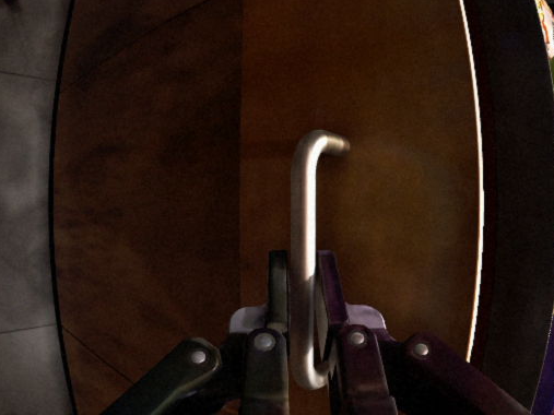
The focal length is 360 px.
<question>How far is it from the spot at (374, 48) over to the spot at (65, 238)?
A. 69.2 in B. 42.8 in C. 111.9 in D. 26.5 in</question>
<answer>D.</answer>
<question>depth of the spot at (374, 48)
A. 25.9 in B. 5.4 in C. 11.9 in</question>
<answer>B.</answer>
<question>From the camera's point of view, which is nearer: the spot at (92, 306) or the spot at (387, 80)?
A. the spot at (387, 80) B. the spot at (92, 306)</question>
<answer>A.</answer>
